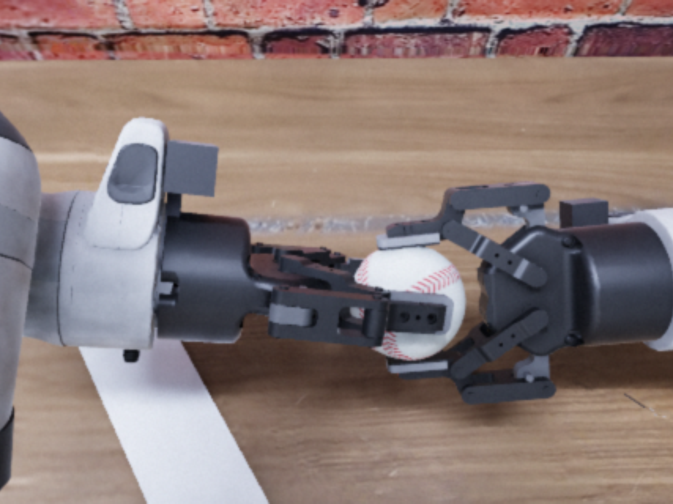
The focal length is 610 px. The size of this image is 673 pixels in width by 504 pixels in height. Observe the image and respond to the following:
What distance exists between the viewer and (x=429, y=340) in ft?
1.200

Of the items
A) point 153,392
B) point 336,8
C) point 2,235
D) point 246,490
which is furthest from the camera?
point 336,8

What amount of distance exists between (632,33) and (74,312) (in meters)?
0.740

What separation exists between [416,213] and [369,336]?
34.1 cm

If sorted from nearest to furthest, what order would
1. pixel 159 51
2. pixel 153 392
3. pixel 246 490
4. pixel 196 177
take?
pixel 196 177 < pixel 246 490 < pixel 153 392 < pixel 159 51

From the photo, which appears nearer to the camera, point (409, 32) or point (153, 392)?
point (153, 392)

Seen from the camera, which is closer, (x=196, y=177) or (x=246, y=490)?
(x=196, y=177)

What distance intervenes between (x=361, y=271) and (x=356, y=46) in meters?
0.472

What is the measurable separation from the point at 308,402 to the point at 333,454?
4.8cm

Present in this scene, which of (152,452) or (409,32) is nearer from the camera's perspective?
(152,452)

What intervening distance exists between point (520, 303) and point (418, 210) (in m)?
0.266

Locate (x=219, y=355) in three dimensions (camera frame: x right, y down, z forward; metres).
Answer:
(-0.104, 0.092, 0.540)

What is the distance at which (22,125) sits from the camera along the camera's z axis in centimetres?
69.4

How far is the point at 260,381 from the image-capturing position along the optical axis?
1.728 feet

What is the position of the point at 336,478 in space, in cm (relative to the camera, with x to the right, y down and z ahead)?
(0.0, 17.9, 48.3)

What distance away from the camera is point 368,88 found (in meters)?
0.740

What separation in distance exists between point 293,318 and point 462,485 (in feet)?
0.862

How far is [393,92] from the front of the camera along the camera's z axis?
0.737m

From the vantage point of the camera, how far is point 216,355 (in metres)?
0.540

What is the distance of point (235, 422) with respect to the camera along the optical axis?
50.6 centimetres

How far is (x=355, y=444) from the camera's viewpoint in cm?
49.9

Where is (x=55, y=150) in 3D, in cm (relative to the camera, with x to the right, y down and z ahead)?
(-31.3, -11.4, 67.3)

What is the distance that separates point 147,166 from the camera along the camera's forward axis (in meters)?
0.309
